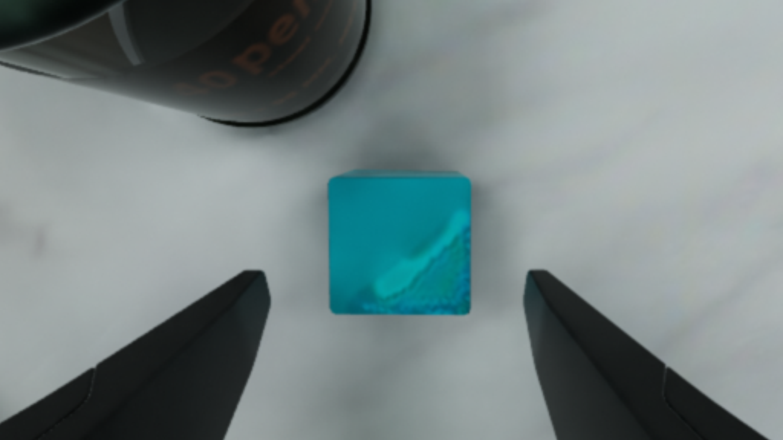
**What depth would a depth sensor at the camera report for the teal cube at pixel x=378, y=245? Tell me briefly.**
107 millimetres from the camera.

**60 millimetres of clearance, enough for the teal cube at pixel x=378, y=245? Answer yes or no.**
Yes.

